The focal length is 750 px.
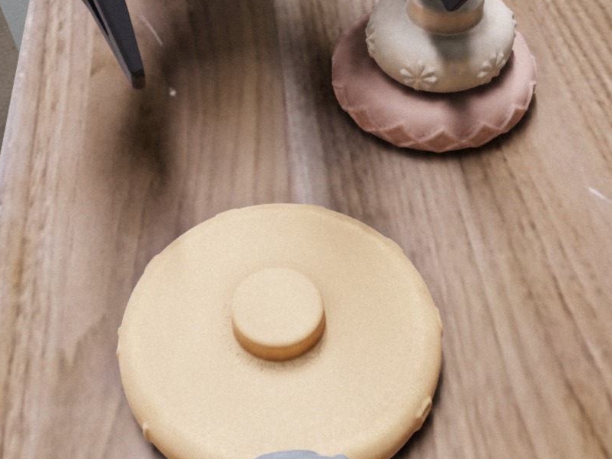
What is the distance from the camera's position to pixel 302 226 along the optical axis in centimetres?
23.2

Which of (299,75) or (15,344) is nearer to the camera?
(15,344)

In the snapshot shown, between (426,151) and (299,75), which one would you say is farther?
(299,75)

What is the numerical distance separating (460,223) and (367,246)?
4.3 cm

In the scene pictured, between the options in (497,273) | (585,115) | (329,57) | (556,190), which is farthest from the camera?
(329,57)

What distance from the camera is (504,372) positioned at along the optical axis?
22.1 cm

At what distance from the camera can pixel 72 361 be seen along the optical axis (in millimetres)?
223

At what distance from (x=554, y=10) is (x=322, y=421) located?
0.709ft

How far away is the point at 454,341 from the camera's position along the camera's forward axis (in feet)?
0.746

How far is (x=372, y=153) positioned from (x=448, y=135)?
0.028 metres

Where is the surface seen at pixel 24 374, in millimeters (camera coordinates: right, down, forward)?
(-85, 44, 221)

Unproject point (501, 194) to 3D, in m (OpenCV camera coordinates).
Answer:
(0.068, -0.012, 0.262)

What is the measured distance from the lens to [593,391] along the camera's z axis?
21.7cm

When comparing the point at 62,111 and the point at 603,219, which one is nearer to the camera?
the point at 603,219

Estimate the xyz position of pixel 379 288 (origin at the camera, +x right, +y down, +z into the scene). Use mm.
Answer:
(21, 17, 218)

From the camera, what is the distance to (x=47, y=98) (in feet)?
0.961

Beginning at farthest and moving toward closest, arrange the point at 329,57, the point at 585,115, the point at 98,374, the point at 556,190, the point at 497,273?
the point at 329,57 → the point at 585,115 → the point at 556,190 → the point at 497,273 → the point at 98,374

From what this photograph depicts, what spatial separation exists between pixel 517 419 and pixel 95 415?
121mm

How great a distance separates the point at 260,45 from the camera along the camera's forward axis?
0.310m

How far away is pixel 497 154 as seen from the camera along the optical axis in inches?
10.75

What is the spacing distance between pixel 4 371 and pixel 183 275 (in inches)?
2.45

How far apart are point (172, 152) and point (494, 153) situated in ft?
0.386

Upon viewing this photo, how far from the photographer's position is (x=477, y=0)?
0.837ft
